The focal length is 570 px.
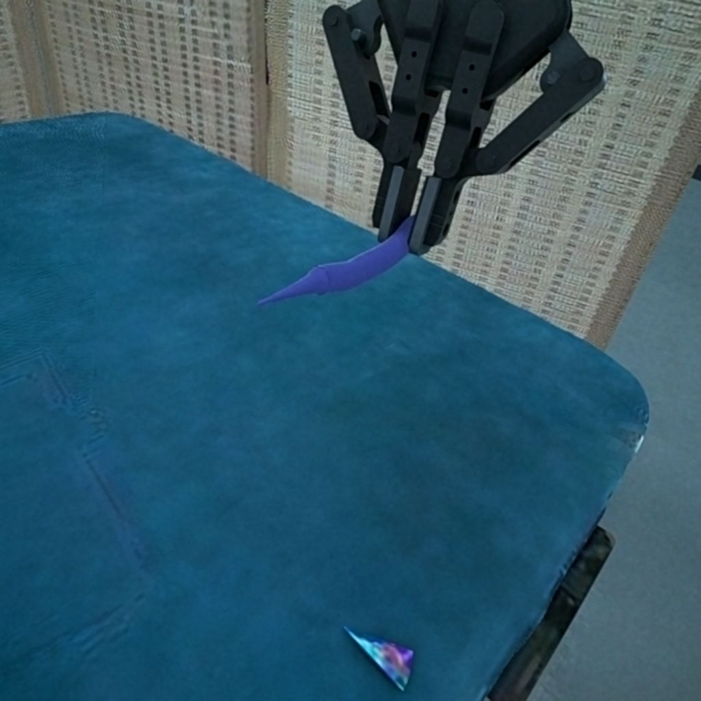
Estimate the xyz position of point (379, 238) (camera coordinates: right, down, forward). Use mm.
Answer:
(14, -55, 280)

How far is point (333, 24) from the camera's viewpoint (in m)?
0.257

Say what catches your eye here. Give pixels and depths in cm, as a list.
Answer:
- purple strip [350,269]: 24.3 cm
- small colourful triangle [397,660]: 22.4 cm

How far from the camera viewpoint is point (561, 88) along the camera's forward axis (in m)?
0.227

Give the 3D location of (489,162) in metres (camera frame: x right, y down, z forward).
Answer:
(0.060, -0.081, 0.245)

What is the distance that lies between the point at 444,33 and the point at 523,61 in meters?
0.036

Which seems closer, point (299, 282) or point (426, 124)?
point (299, 282)

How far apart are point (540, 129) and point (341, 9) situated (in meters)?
0.105

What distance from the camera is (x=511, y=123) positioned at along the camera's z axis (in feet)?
0.781

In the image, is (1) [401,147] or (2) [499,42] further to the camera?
(1) [401,147]

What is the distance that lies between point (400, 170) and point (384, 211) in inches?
0.81

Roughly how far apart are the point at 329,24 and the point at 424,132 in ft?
0.210

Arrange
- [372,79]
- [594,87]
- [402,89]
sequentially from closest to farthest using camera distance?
1. [594,87]
2. [402,89]
3. [372,79]

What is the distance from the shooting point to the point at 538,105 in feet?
0.761

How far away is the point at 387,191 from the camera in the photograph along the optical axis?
27.5 centimetres

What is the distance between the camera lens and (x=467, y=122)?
0.795 ft

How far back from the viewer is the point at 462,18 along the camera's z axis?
0.774 ft

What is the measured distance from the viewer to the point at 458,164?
9.93 inches
